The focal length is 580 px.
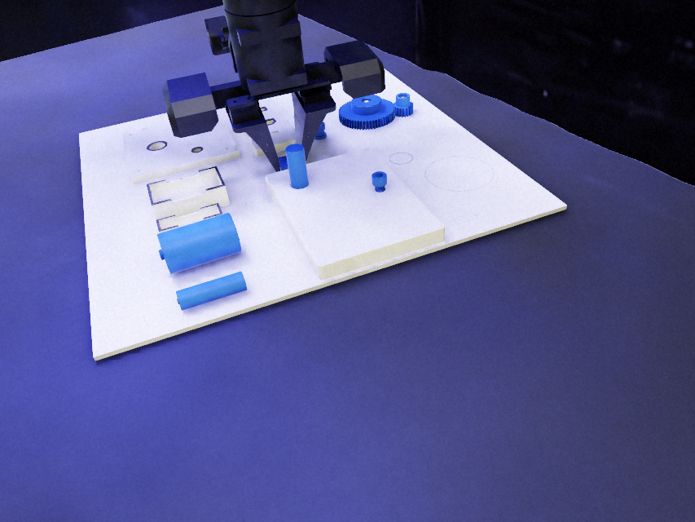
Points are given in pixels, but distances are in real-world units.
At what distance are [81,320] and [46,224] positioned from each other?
156 mm

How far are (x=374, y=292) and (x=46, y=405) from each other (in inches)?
9.12

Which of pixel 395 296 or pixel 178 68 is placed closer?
pixel 395 296

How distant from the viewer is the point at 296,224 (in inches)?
18.39

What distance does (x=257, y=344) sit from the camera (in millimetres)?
395

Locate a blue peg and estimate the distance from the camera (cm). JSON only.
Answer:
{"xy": [299, 159], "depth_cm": 49.3}

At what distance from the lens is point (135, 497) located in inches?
12.33

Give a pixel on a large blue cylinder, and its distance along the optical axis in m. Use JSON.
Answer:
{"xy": [182, 253], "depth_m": 0.435}

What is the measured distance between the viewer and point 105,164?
1.991ft

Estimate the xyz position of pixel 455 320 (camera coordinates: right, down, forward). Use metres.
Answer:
(0.074, 0.041, 0.398)

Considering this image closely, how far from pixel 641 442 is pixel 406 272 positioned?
19.1 centimetres

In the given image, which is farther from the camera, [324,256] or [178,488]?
[324,256]

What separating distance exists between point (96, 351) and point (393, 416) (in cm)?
20.8

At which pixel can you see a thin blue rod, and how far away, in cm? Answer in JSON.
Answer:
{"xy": [192, 294], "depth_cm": 41.2}

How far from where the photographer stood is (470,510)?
29.4 cm

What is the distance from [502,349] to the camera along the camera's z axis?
0.38 meters

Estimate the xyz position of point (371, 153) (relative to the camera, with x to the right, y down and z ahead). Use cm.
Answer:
(2.2, -10.1, 54.9)

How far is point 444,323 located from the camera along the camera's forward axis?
1.302 ft

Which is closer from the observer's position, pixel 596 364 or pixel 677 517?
pixel 677 517

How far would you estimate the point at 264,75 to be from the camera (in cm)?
46.7
